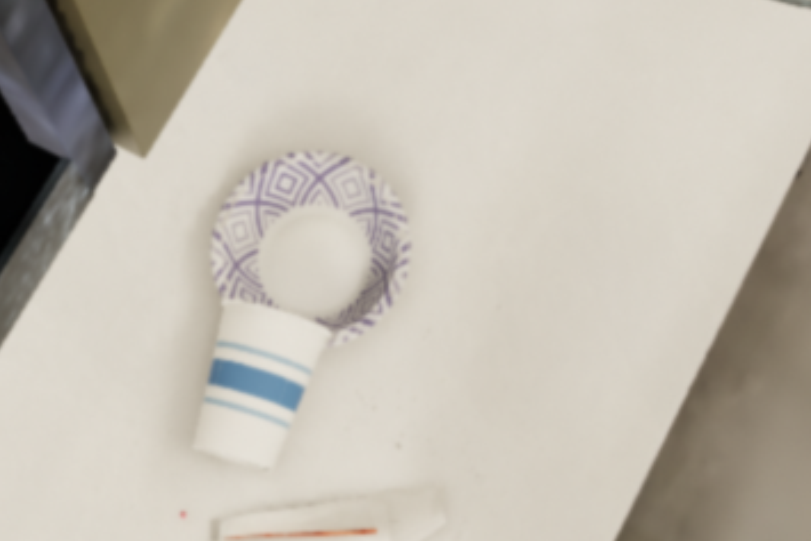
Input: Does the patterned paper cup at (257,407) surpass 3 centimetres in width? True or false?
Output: true
